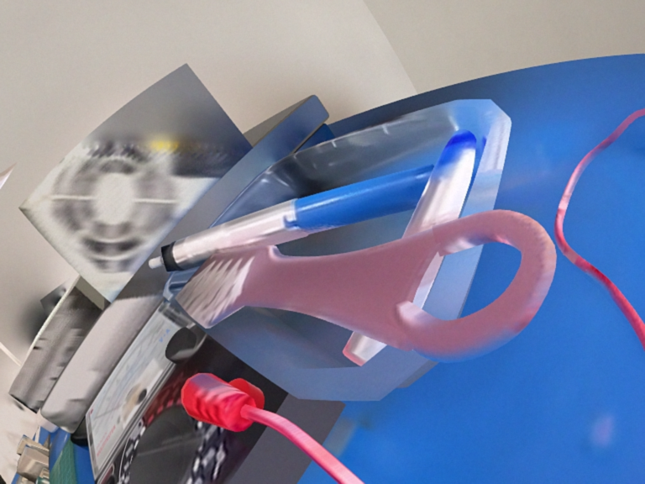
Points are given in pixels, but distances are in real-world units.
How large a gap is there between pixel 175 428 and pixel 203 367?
0.027 meters

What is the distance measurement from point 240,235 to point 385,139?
9.3cm

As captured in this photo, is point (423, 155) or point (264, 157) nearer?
point (423, 155)

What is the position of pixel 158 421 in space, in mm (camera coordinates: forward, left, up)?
(88, 62, -68)

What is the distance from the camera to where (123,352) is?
0.160 metres

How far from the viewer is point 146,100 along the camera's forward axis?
0.161 m

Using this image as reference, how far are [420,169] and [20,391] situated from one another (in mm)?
275

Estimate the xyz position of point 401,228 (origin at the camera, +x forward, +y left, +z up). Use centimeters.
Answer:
(13.4, -3.6, 0.6)

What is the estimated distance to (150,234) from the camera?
0.170 meters

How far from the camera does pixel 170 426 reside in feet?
0.271

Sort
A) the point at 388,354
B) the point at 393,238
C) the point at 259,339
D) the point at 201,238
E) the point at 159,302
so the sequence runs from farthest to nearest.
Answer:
the point at 159,302 → the point at 201,238 → the point at 393,238 → the point at 259,339 → the point at 388,354

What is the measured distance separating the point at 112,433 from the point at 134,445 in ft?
0.100

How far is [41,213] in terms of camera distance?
121mm

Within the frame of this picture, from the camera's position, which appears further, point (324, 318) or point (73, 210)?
point (73, 210)

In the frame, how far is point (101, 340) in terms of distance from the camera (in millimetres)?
150

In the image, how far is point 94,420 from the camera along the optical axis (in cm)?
11.8

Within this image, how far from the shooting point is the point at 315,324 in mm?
121
